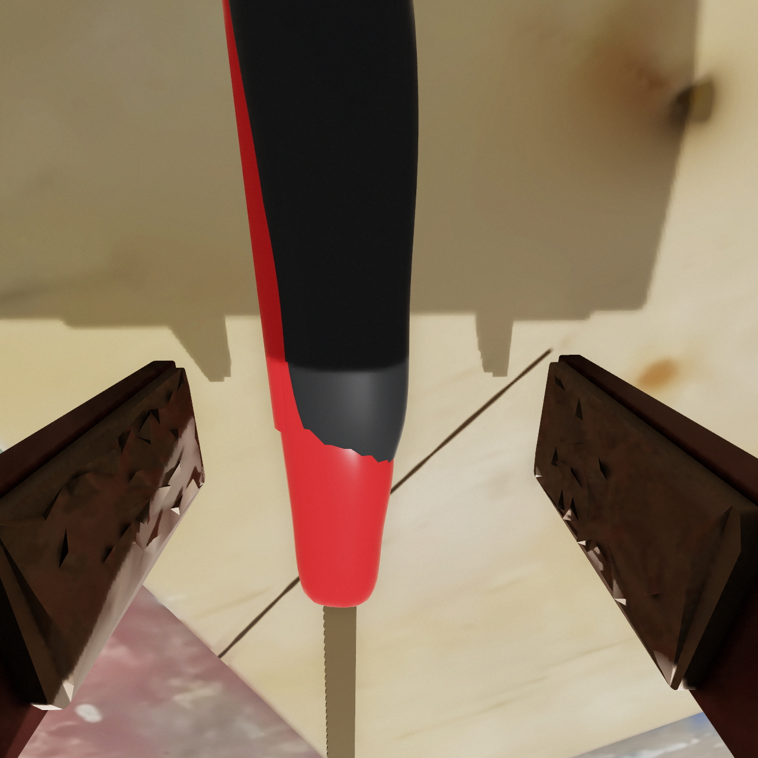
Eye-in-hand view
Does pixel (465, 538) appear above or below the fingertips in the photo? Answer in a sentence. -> Pixel (465, 538) appears below the fingertips in the photo.
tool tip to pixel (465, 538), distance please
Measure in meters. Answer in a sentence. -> Distance from the claw tips to pixel (465, 538) is estimated at 0.066 m.
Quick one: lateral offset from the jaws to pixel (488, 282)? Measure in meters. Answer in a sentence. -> The sideways correction needed to align the end effector with pixel (488, 282) is 0.027 m right.
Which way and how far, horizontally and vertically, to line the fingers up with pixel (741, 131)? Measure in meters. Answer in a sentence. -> Along its own axes, the gripper should go toward pixel (741, 131) by 0.076 m right and 0.050 m up.
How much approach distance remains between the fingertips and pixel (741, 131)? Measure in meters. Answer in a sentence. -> The along-axis distance from the fingertips to pixel (741, 131) works out to 0.030 m.
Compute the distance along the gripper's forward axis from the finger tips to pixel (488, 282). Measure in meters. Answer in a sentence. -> Projected onto the approach axis, the distance from the fingertips to pixel (488, 282) comes to 0.030 m.
